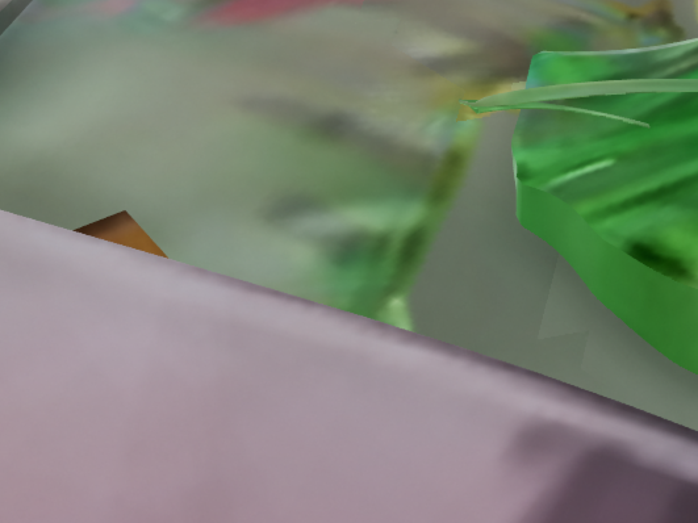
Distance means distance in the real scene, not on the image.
The vector from the spot at pixel (334, 410) to the spot at pixel (210, 302) has a length of 3 centimeters.
Along the camera's viewing axis, the spot at pixel (210, 302) is 38 centimeters out.
As the crow flies, the spot at pixel (243, 427) to the spot at pixel (571, 469) is 5 centimeters.
The spot at pixel (334, 410) sits 36 centimeters from the camera.
Looking through the camera, the spot at pixel (44, 513) is about 34 centimeters away.
Looking through the camera, the spot at pixel (571, 469) is about 35 centimeters away.
